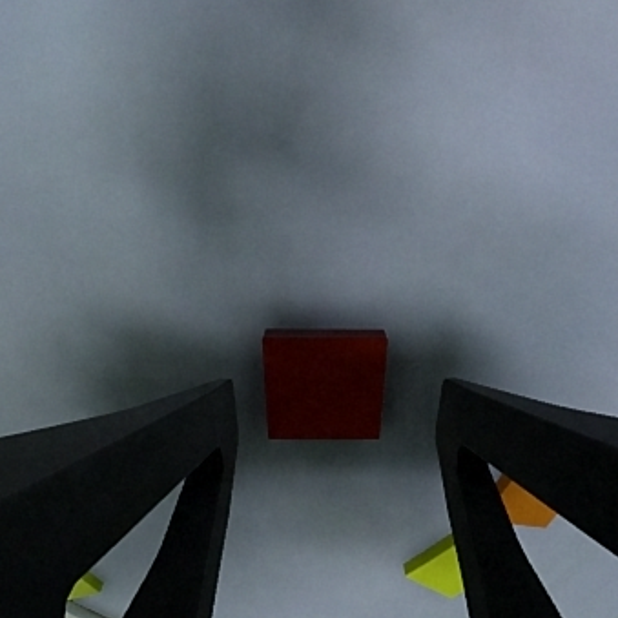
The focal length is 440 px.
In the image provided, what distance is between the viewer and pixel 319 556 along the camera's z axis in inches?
4.75

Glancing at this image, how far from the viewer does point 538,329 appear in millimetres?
93

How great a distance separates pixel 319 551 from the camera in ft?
0.392

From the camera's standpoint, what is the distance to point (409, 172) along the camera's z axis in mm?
82

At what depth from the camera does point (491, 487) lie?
6.6 centimetres

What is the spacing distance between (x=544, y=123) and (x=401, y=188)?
3.5cm

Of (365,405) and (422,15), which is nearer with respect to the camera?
(422,15)

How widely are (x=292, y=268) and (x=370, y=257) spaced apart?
0.053ft

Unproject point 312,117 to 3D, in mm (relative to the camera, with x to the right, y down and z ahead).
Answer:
(1, -37, 79)

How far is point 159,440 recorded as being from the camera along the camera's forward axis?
4.5 cm

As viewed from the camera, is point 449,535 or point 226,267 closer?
point 226,267

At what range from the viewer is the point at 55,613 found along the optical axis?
23 mm

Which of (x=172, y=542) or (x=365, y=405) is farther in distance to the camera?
(x=365, y=405)

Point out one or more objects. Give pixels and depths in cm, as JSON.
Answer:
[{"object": "red square tile", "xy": [327, 398], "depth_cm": 9.3}]

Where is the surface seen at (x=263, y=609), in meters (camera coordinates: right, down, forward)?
(-0.017, 0.110, 0.133)

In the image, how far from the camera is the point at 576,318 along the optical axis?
0.092 meters

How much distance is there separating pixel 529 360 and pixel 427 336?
0.028m

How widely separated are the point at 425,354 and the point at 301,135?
0.054 metres
